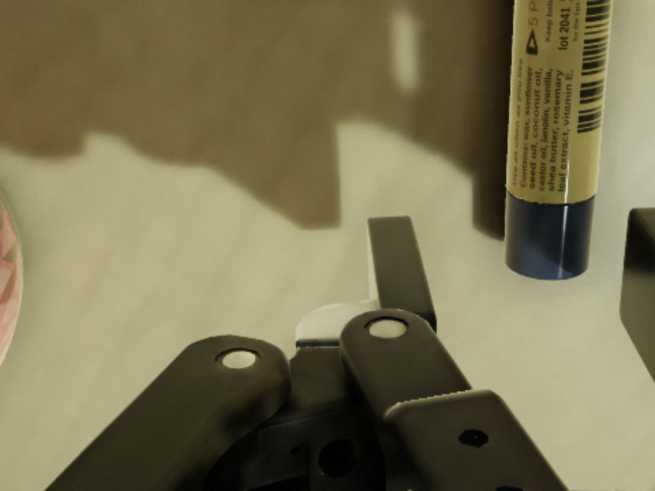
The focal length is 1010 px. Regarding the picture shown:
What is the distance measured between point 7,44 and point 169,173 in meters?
0.04

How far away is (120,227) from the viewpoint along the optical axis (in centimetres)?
19.3

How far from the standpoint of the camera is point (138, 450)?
0.342 ft

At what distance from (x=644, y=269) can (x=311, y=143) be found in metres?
0.06

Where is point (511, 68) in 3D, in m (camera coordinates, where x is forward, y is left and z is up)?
(0.182, -0.033, 0.032)

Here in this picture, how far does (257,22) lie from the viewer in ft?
0.58

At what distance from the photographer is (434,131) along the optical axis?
186mm

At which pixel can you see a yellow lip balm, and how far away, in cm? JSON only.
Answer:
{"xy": [545, 40], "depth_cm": 16.4}

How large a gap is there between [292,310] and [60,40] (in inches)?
2.65

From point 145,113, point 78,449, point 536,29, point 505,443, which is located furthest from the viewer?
point 78,449

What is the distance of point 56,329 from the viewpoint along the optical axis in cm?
20.2

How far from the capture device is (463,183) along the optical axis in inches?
7.49

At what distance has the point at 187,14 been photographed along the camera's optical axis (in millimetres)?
178

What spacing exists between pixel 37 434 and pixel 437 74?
0.11m

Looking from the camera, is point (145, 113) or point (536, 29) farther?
point (145, 113)

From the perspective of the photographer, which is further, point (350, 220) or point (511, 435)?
point (350, 220)

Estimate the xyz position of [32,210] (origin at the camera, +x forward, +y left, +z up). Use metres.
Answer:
(0.192, 0.056, 0.007)

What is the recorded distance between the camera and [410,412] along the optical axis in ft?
0.33
